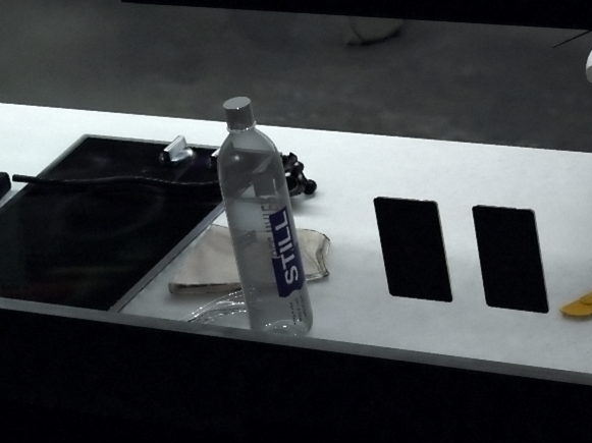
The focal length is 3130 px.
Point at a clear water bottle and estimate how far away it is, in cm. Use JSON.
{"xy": [255, 252], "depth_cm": 347.2}
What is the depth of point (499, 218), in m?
3.087
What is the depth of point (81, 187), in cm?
398.6
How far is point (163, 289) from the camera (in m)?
3.713
